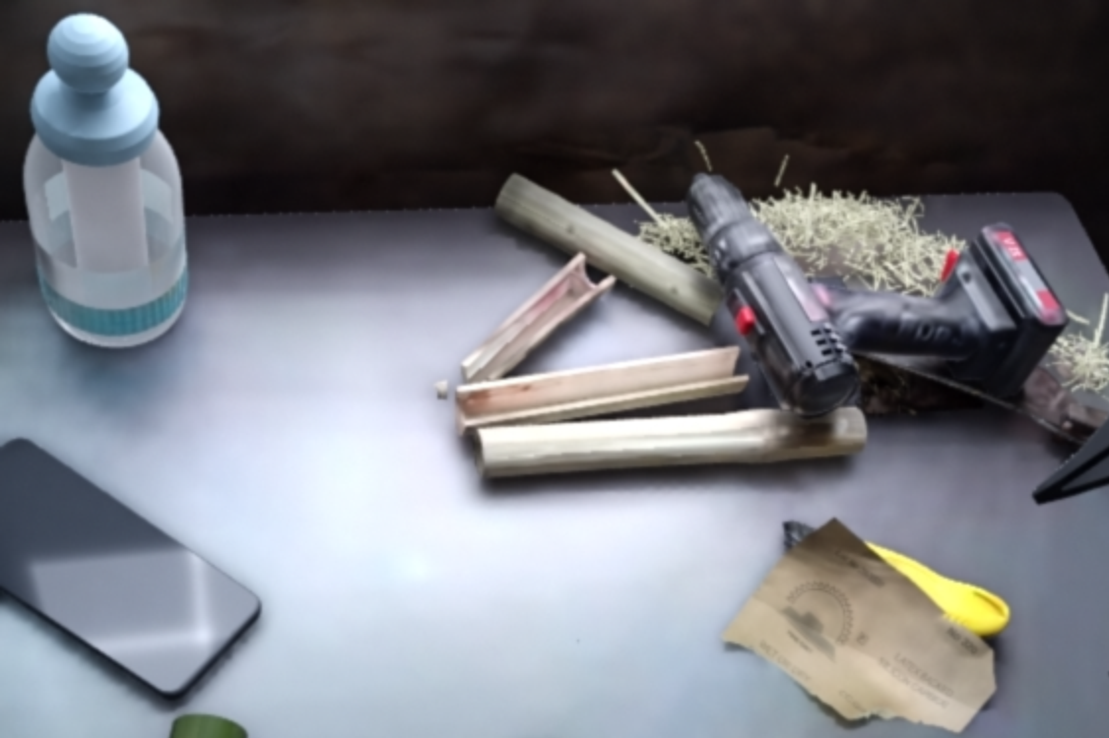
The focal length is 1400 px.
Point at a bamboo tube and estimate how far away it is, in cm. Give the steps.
Pixel: (599, 241)
Opposite edges: (500, 192), (718, 305)
Size in pixels = sqrt((718 - 500)^2 + (305 - 192)^2) = 246 px
Physical size: about 17.1 cm
Depth = focal length * physical size / size in pixels = 1400 * 17.1 / 246 = 97.3 cm
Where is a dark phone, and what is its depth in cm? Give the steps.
Pixel: (166, 624)
Opposite edges: (61, 632), (141, 515)
Size in pixels = sqrt((141 - 61)^2 + (632 - 515)^2) = 142 px
Physical size: about 8.1 cm
Depth = focal length * physical size / size in pixels = 1400 * 8.1 / 142 = 79.9 cm
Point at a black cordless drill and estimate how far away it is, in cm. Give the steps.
Pixel: (806, 321)
Opposite edges: (723, 291), (1051, 346)
Size in pixels = sqrt((1051 - 723)^2 + (346 - 291)^2) = 333 px
Physical size: about 22.7 cm
Depth = focal length * physical size / size in pixels = 1400 * 22.7 / 333 = 95.4 cm
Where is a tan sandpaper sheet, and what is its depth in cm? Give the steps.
Pixel: (916, 676)
Opposite edges: (770, 571), (962, 726)
Size in pixels = sqrt((962 - 770)^2 + (726 - 571)^2) = 247 px
Physical size: about 15.1 cm
Depth = focal length * physical size / size in pixels = 1400 * 15.1 / 247 = 85.6 cm
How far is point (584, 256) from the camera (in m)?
0.96
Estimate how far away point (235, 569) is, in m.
0.81
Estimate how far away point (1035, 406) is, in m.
0.99
